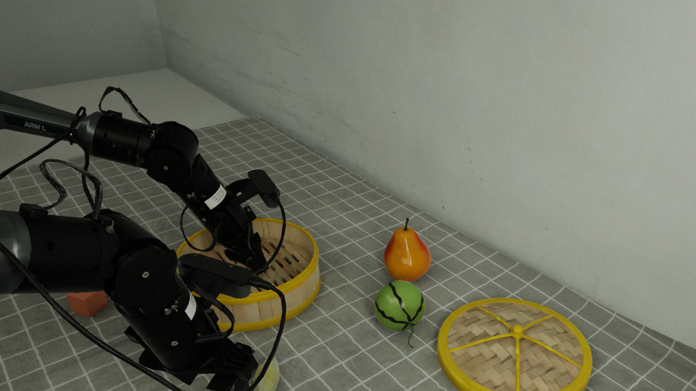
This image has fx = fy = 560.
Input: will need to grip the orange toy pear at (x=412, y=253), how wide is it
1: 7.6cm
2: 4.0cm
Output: 1: 7.6cm
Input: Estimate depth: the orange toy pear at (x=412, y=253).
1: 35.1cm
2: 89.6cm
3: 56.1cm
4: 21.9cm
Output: 2: 89.6cm
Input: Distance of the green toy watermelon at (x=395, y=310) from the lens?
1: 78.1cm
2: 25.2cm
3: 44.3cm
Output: 1: 78.1cm
